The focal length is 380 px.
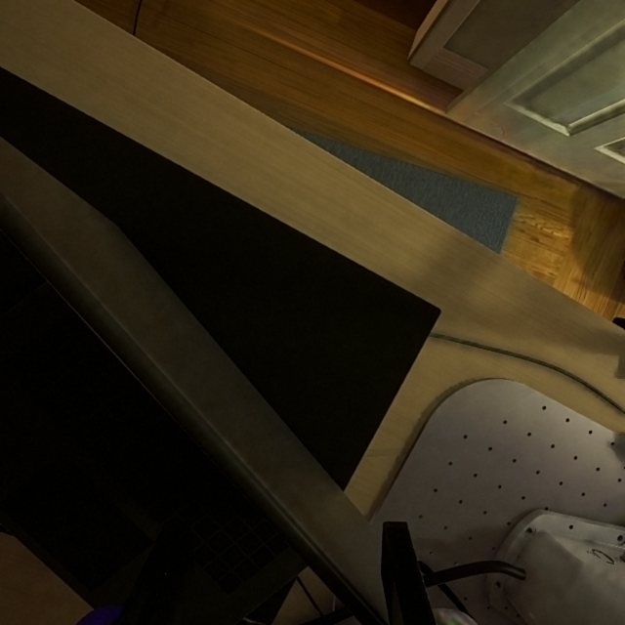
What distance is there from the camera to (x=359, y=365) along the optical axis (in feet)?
1.166

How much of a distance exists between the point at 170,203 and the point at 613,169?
5.174ft

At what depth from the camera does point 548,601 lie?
441mm

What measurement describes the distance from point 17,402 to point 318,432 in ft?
0.826

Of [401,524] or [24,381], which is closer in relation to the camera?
[401,524]

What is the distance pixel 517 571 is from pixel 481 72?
4.616 ft

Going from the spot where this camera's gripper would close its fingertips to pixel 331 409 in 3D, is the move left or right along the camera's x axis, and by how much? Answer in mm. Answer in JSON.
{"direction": "right", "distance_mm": 26}

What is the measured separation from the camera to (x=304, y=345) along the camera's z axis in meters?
0.346

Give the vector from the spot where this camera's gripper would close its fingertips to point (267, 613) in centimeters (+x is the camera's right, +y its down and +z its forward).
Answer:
(-3.6, 21.9, 24.3)

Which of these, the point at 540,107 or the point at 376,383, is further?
the point at 540,107

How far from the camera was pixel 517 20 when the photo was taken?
3.383 ft

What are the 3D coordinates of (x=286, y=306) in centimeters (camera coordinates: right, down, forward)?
(-2.3, -0.6, 34.0)

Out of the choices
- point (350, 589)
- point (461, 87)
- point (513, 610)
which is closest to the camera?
point (350, 589)

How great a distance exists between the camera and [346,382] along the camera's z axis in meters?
0.356

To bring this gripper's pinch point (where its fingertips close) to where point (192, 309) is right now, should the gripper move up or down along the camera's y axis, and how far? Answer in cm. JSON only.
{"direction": "up", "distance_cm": 7.9}

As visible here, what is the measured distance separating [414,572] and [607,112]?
4.595 ft

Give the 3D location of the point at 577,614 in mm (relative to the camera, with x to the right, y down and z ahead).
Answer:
(296, 337, 426)

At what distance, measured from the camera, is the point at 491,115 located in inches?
49.85

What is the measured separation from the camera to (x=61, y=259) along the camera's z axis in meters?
0.090

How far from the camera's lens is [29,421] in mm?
310

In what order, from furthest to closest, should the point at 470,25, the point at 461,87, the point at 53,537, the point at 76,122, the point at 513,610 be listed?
the point at 461,87, the point at 470,25, the point at 513,610, the point at 53,537, the point at 76,122

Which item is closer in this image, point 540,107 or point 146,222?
point 146,222

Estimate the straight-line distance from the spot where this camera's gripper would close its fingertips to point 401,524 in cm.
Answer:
3.9

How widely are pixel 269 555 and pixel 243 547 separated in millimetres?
25

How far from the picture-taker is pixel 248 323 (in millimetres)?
338

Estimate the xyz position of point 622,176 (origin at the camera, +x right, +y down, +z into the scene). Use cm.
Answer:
(108.4, -47.6, 133.6)

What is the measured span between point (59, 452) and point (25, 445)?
2.6 cm
